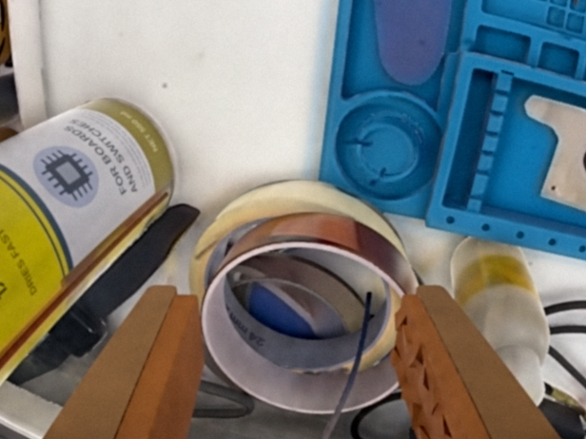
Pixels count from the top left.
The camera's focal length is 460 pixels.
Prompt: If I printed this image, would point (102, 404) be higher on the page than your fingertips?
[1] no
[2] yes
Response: 1

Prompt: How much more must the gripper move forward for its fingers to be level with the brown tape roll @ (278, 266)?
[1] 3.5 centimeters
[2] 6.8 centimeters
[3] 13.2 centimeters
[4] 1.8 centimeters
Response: 3

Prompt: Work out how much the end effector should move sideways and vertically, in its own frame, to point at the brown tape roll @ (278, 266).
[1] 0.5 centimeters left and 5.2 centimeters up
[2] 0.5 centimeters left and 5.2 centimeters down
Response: 2

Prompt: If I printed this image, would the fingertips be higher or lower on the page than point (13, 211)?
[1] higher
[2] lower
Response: 2

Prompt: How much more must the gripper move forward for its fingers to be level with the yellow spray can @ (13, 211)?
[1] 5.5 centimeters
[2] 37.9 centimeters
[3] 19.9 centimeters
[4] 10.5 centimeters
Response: 1

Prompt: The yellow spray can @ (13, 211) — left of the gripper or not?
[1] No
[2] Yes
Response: 2

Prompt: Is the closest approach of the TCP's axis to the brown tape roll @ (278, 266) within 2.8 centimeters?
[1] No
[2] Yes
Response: 1

